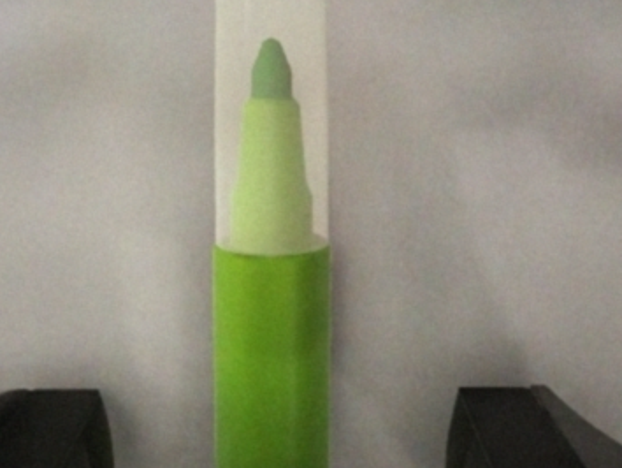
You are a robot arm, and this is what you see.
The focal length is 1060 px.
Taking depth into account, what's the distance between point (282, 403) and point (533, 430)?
Around 30 millimetres
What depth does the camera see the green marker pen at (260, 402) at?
Around 128 millimetres
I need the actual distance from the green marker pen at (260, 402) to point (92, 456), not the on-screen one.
Around 21 millimetres
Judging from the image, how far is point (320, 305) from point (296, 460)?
Around 19 millimetres
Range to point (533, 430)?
Around 126 millimetres
